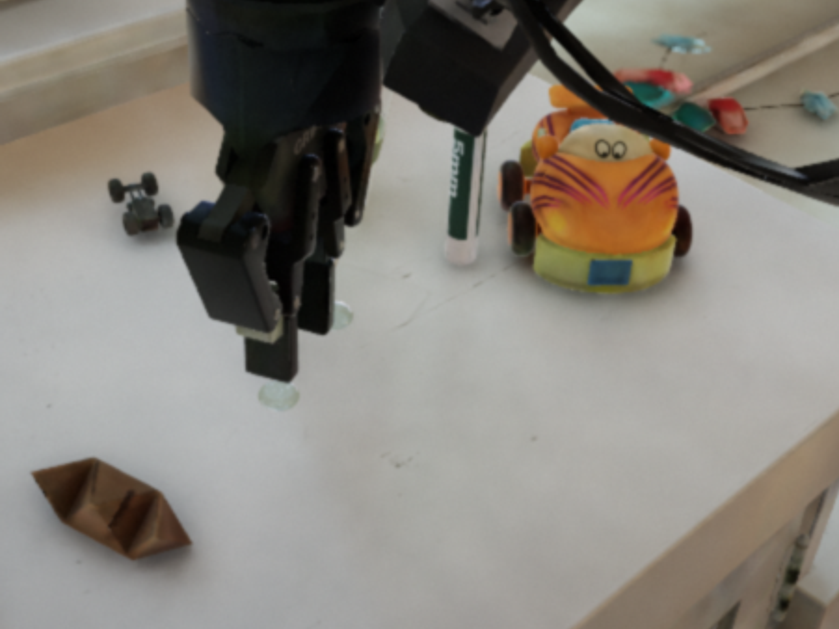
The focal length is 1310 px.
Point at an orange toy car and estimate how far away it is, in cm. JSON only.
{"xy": [618, 246], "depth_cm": 67.4}
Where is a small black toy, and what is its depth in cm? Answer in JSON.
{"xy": [140, 220], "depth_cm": 68.9}
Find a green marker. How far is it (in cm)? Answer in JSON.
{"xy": [471, 203], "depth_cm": 67.7}
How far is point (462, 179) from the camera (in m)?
0.668
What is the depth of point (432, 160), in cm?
78.6
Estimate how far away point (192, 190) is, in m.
0.738
